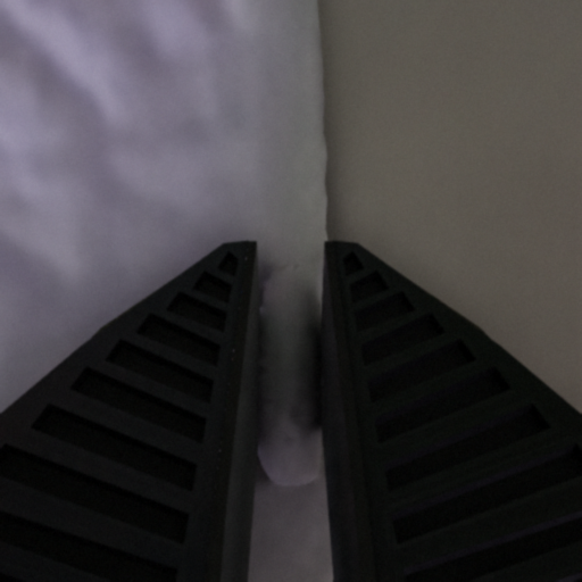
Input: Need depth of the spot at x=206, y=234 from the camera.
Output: 9.9 cm, roughly.
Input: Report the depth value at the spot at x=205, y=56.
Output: It's about 10.1 cm away.
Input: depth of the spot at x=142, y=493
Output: Roughly 4.5 cm.
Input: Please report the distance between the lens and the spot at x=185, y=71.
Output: The spot at x=185, y=71 sits about 10.2 cm away.
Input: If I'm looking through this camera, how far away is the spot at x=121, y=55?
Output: The camera is 10.4 cm from the spot at x=121, y=55.
